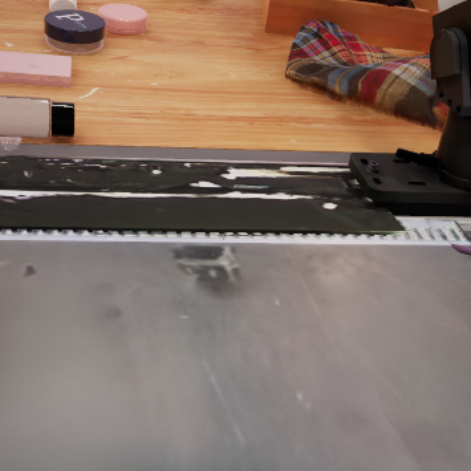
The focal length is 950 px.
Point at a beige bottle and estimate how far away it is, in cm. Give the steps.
Position in the image: (15, 128)
Endpoints: (6, 149), (9, 95)
Size in pixels = √((9 − 6)² + (149 − 95)²) = 54 px
Actual size ≈ 4.6 cm
Distance from the camera = focal length × actual size / size in pixels = 950 × 4.6 / 54 = 80.9 cm
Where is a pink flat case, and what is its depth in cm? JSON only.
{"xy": [56, 69], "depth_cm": 92.7}
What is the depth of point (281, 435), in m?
0.554
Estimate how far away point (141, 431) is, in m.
0.542
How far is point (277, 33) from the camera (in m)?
1.124
